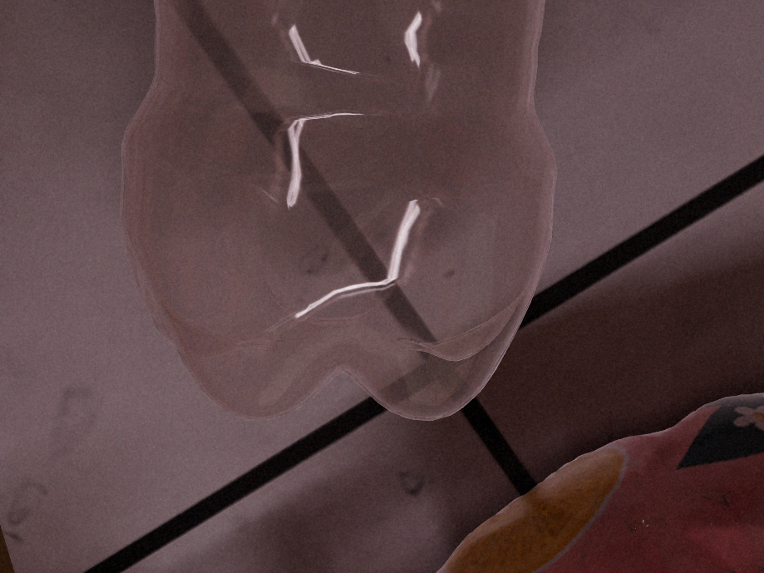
**How deep is the clear plastic bottle at x=308, y=164 relative to the fingertips, in the gripper's pointing direction?
(A) 4.2 cm
(B) 2.0 cm
(C) 2.9 cm
(D) 1.4 cm**
A

**Horizontally speaking, is the clear plastic bottle at x=308, y=164 right of the tool tip?
(A) No
(B) Yes**
A

**Lateral shift needed to align the end effector with the surface at x=585, y=127?
(A) left 2.4 cm
(B) right 2.4 cm**
B

**How far is the surface at x=73, y=438 from where the fingertips are?
(A) 26.7 cm
(B) 12.6 cm**
B

**sideways offset the surface at x=599, y=415 vs gripper
(A) left 3.0 cm
(B) right 3.0 cm**
B

